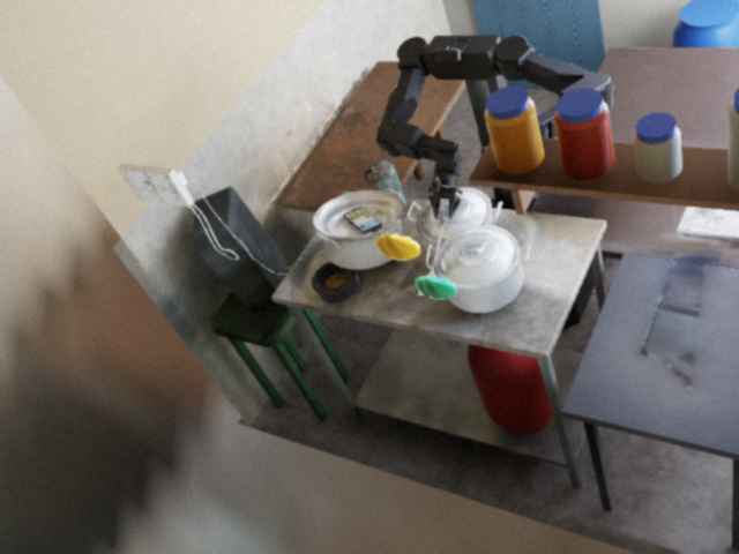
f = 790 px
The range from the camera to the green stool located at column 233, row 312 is 11 feet.
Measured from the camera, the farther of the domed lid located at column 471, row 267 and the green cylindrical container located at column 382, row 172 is the green cylindrical container.
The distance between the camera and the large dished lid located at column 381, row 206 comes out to 10 feet.
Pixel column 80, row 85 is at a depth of 9 feet.
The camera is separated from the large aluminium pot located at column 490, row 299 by 8 feet.
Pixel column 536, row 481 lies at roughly 10 feet from the camera.
